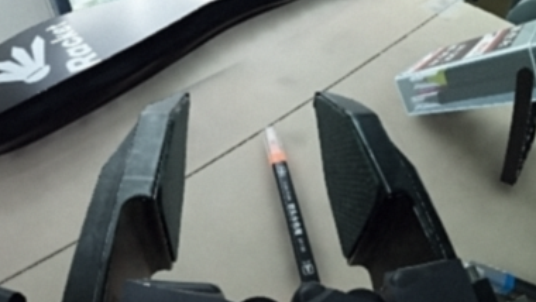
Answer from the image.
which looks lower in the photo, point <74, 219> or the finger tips Point <74, 219>.
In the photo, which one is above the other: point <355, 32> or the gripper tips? Point <355, 32>.
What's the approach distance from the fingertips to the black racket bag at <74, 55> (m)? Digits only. 0.169
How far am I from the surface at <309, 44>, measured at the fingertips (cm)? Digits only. 25.9
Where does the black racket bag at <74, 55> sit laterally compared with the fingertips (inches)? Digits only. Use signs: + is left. 6.0
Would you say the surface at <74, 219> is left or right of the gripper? left
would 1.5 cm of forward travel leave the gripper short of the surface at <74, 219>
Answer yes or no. Yes.
